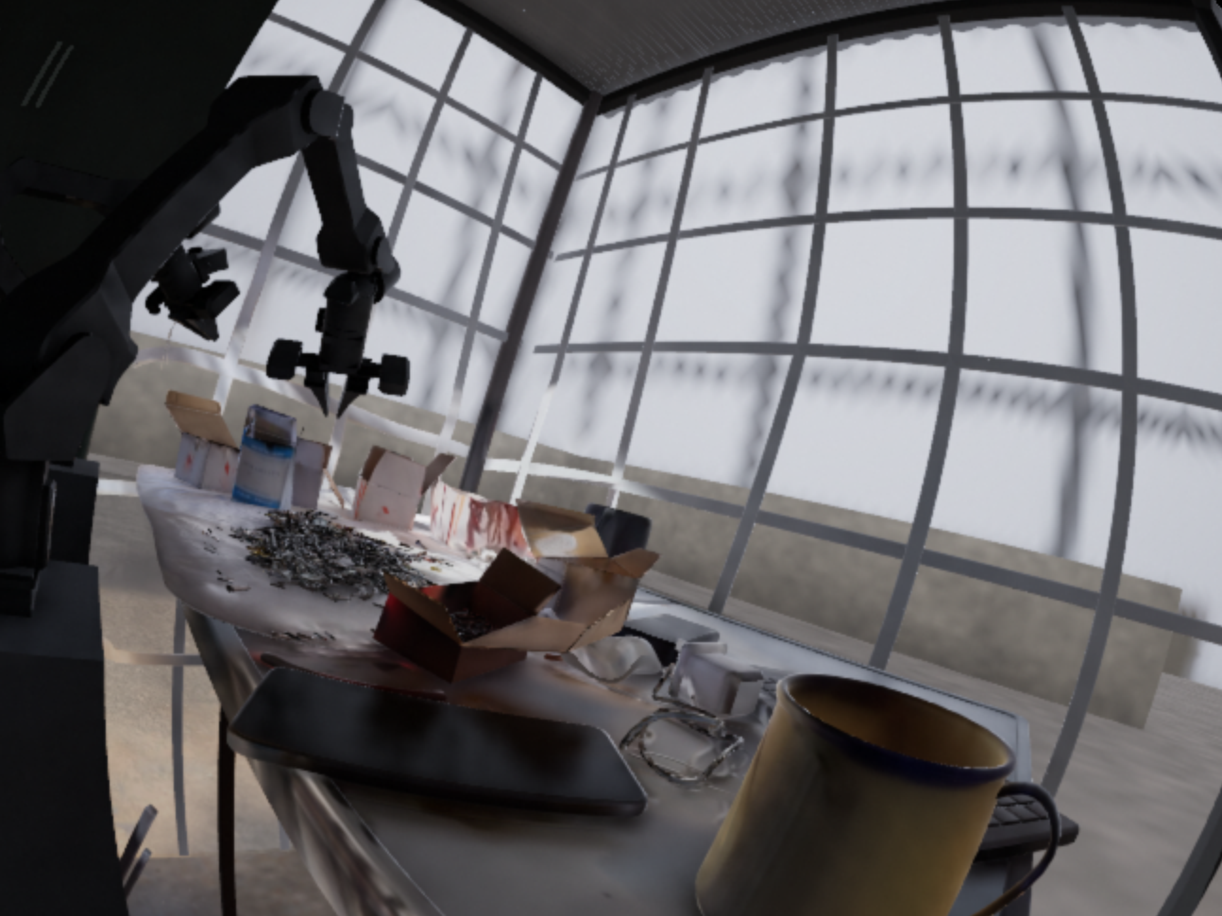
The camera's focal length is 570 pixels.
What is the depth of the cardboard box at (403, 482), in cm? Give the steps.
Physical span ≈ 10.1 cm
Endpoints: (395, 526), (409, 457)
Span in the image = √((409 − 395)² + (526 − 457)²) = 70 px
Depth = focal length × physical span ÷ span in the image = 570 × 10.1 ÷ 70 = 82.2 cm
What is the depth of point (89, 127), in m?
0.601
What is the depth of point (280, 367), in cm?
63.4
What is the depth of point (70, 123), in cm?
57.3
